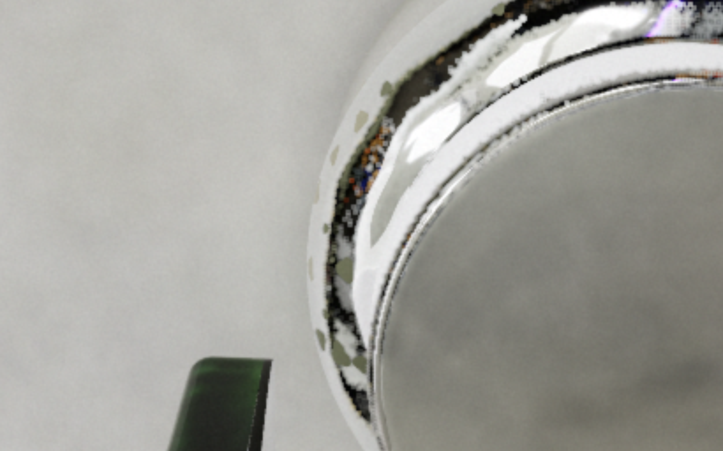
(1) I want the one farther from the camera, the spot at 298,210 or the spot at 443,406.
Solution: the spot at 298,210
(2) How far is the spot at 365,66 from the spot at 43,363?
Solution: 6.7 centimetres
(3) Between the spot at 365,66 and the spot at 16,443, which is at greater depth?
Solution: the spot at 16,443
